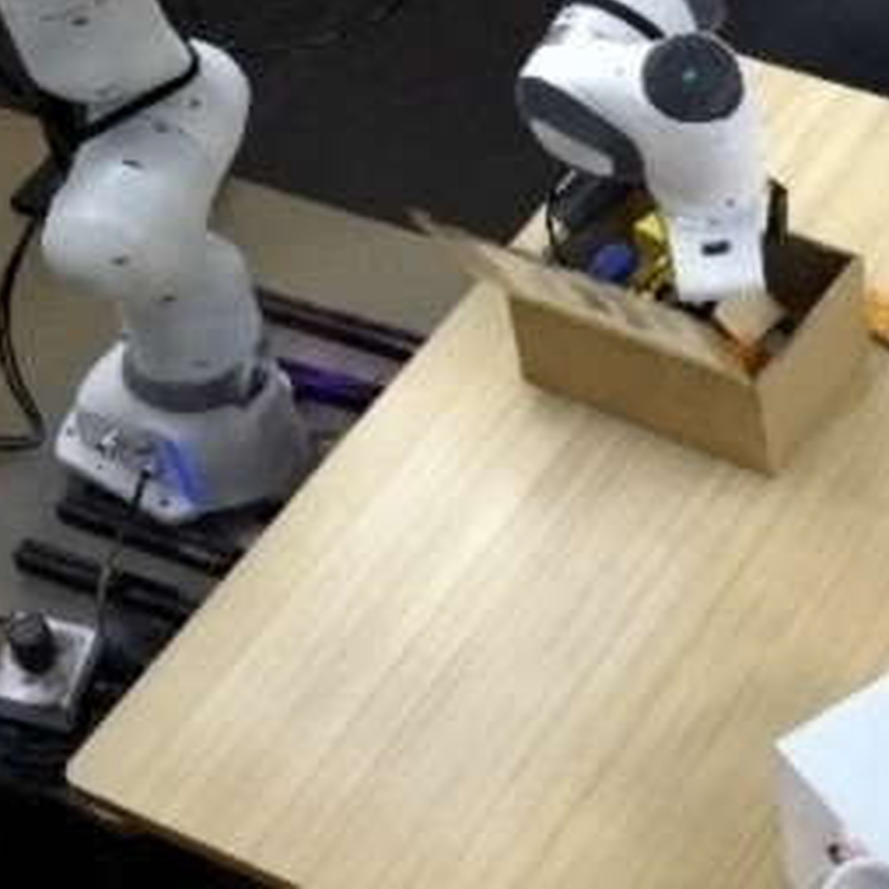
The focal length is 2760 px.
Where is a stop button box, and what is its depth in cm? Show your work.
Position in the image: (43, 666)
Opposite edges: (37, 734), (67, 623)
Apparent size = √((67 − 37)² + (734 − 623)²) = 115 px
True size ≈ 9.1 cm
Depth = focal length × true size ÷ apparent size = 2760 × 9.1 ÷ 115 = 218.4 cm
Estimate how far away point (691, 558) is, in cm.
207.4
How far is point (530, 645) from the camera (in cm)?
202.2
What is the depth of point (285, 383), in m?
2.486
